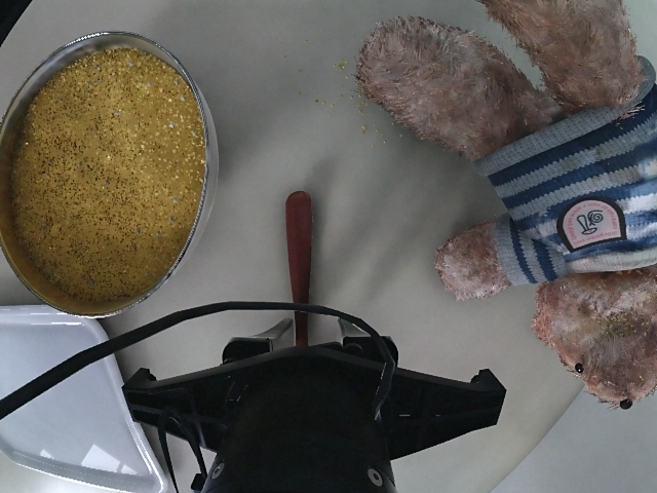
Distance, the dark red spoon located at (298, 255) to the teddy bear located at (597, 190)? (Unit: centimetres) Format: JSON
Answer: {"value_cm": 16.8}
Camera-to-pixel (217, 116) range? (Unit: centimetres) Format: JSON
Answer: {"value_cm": 18.4}
How far away from the viewer does the dark red spoon located at (298, 255) sit? (Unit: centimetres) Format: JSON
Answer: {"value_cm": 19.7}
how far away is the teddy bear located at (597, 190) from the camera in this shot
(Unit: centimetres) Format: JSON
Answer: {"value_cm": 10.6}
For this image, determine the depth of pixel (456, 36). (Unit: centimetres) Format: JSON
Answer: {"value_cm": 12.6}
Give the range difference of pixel (366, 4) relative to pixel (415, 421). (Unit: centimetres) Format: JSON
Answer: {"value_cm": 7.1}
Please tell me the depth of pixel (190, 188) as seen from the camera. (Unit: centimetres) Format: JSON
Answer: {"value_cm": 13.7}
In this picture, how far from the camera is pixel (31, 142)? (Unit: centimetres) Format: JSON
Answer: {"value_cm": 11.8}
